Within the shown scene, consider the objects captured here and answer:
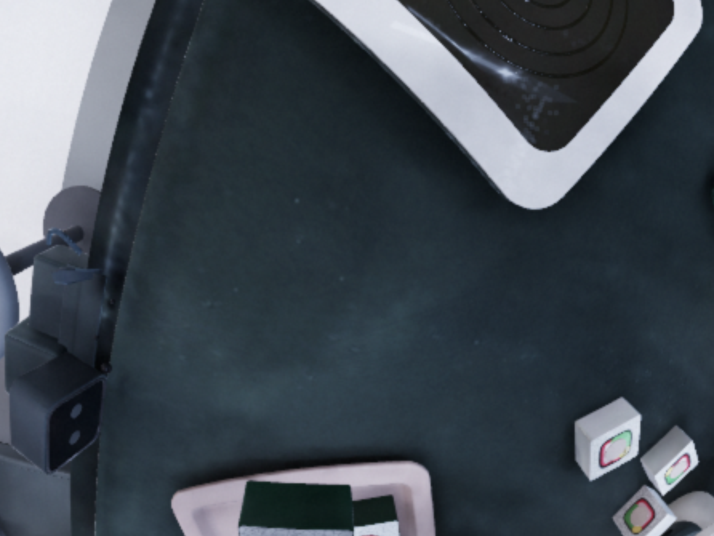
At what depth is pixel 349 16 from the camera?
0.134m

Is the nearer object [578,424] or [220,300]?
[220,300]

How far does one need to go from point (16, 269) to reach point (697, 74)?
90.5 centimetres

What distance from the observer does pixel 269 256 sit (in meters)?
0.189

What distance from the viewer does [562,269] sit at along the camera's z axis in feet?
0.675

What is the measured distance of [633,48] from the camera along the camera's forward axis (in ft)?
0.476

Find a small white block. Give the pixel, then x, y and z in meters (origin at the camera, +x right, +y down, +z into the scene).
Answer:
(639, 516), at (0.220, 0.184, 0.253)

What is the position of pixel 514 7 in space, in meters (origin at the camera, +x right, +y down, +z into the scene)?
(0.061, -0.095, 0.137)

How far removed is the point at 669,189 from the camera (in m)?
0.201

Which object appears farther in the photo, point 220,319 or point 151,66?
point 220,319

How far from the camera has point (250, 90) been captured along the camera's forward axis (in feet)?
0.551

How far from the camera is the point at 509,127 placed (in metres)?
0.150

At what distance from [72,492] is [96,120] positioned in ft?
2.857

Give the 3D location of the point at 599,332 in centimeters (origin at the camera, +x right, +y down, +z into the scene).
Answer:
(13.5, 3.5, 21.9)

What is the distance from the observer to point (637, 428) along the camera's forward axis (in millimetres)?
218

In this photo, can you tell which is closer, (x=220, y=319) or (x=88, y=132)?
(x=220, y=319)

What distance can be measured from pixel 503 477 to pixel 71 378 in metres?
0.247

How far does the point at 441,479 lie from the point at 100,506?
0.712ft
